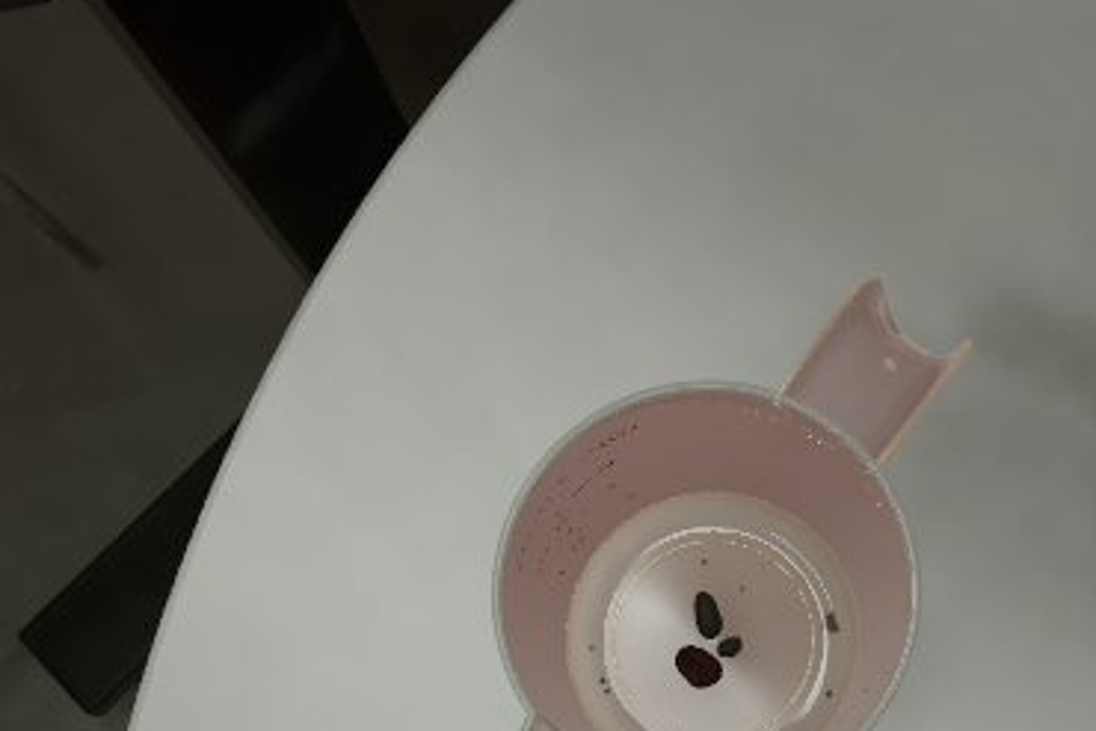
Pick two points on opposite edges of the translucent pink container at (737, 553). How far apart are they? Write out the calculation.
True size ≈ 8.3 cm
Endpoints: (509, 510), (920, 588)
Size in the image = √((920 - 509)² + (588 - 510)²) = 418 px
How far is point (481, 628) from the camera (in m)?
0.45
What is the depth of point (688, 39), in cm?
47.9
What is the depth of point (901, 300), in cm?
46.1
